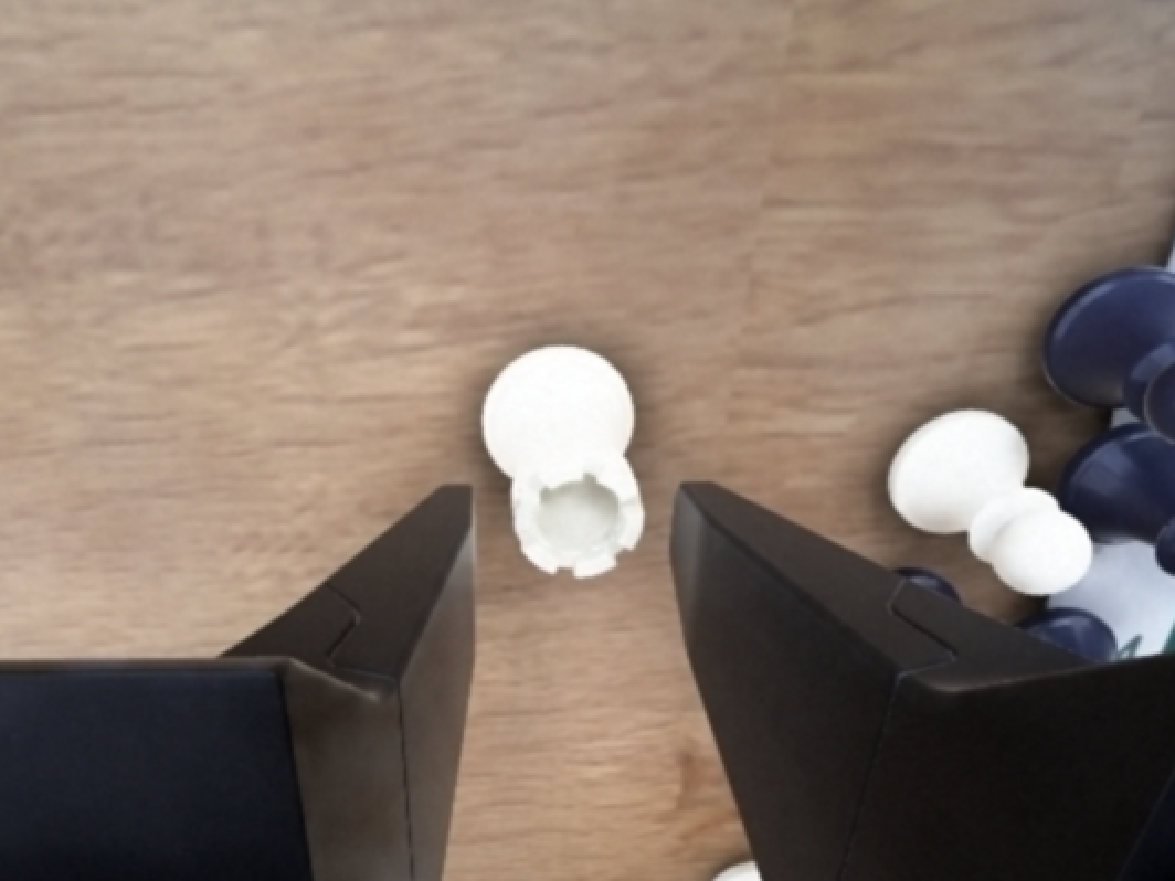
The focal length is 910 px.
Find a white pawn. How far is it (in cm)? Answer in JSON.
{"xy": [1041, 539], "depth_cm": 11.9}
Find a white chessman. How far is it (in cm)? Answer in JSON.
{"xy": [566, 431], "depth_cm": 12.2}
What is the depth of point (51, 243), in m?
0.131
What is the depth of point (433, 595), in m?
0.076
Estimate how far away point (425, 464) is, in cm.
14.8
